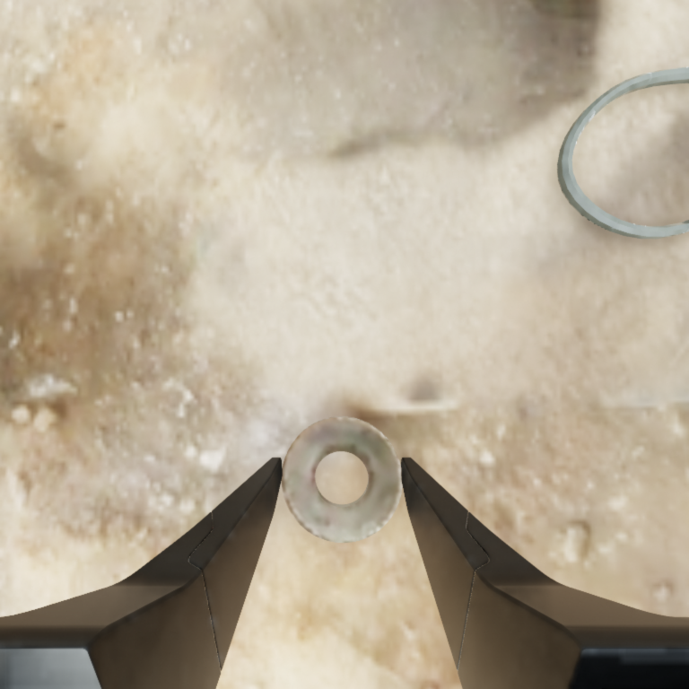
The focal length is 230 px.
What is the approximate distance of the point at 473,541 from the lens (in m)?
0.062

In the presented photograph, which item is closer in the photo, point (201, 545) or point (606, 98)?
point (201, 545)

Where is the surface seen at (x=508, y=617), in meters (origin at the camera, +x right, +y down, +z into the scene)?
(0.032, 0.054, 0.045)

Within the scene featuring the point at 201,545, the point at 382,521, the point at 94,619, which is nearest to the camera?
the point at 94,619

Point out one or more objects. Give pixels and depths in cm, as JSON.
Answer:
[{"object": "small grey disc", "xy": [296, 465], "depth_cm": 10.7}, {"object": "grinder power cord", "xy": [573, 194], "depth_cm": 11.7}]

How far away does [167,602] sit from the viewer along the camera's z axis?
0.148 feet

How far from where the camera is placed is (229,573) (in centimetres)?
6.5

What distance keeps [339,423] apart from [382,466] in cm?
2.8

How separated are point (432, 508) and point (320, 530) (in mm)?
60

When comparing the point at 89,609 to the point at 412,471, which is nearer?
the point at 89,609

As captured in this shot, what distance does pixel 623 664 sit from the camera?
1.30 inches

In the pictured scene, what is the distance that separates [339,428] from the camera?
0.108 m

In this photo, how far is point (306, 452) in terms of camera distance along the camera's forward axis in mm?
107

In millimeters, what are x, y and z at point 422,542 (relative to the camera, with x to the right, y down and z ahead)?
(28, 70, 81)

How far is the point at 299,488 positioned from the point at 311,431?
0.086 feet

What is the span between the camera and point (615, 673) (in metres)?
0.034

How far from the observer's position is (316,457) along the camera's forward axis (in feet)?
0.351
